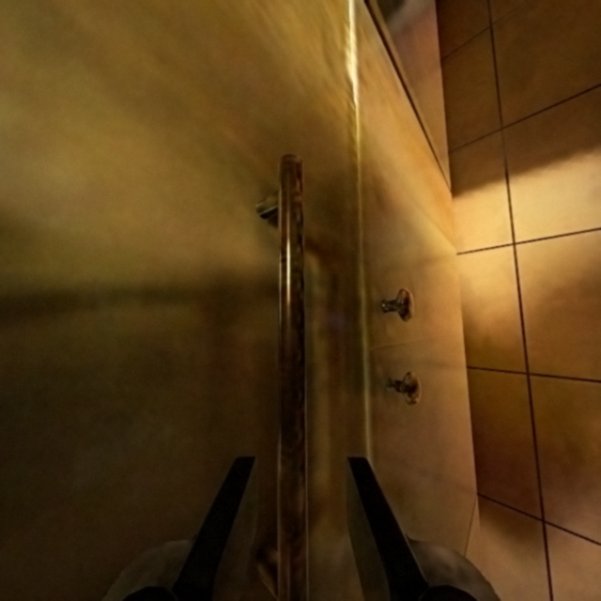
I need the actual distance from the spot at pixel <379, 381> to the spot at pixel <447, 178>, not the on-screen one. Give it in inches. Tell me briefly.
Somewhere around 25.7 inches.
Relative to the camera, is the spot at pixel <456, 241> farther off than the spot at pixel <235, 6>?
yes
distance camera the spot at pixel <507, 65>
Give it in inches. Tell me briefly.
Depth: 26.1 inches.
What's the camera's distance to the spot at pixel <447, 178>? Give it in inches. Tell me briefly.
23.6 inches or so.
